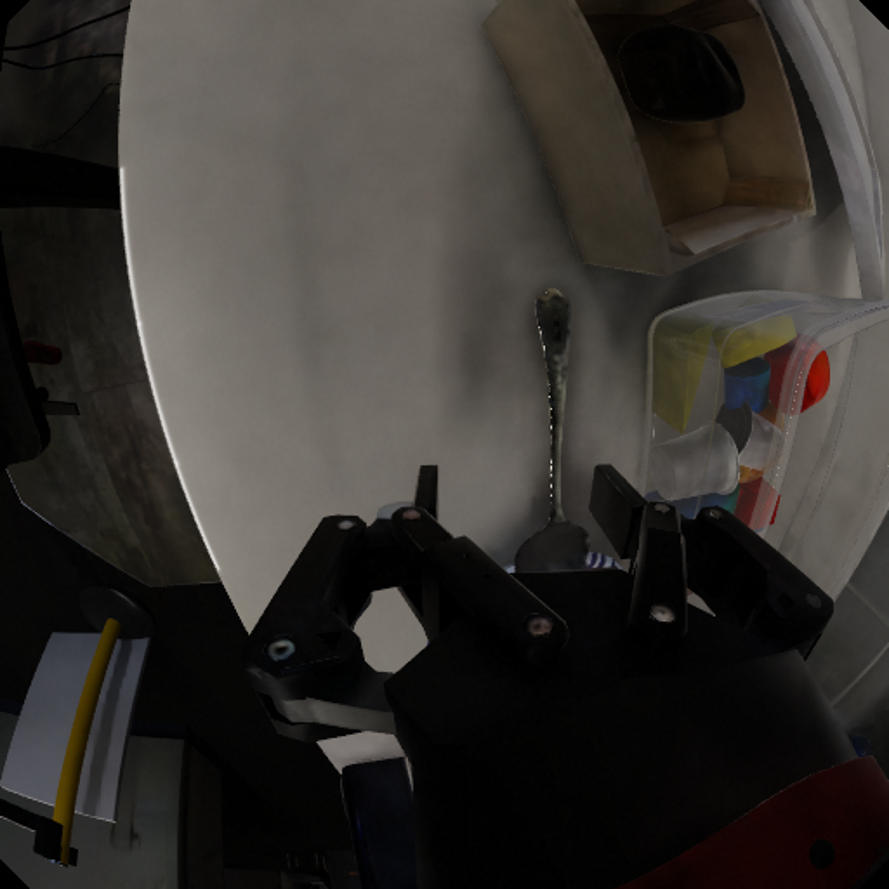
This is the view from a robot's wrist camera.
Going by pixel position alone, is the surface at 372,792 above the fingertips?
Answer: no
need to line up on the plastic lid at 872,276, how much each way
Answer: 251 mm right; 122 mm up
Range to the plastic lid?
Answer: 154 mm
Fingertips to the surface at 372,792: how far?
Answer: 428 mm
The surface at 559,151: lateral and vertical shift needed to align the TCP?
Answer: 21 mm right; 140 mm up
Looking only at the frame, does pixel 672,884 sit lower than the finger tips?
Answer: yes
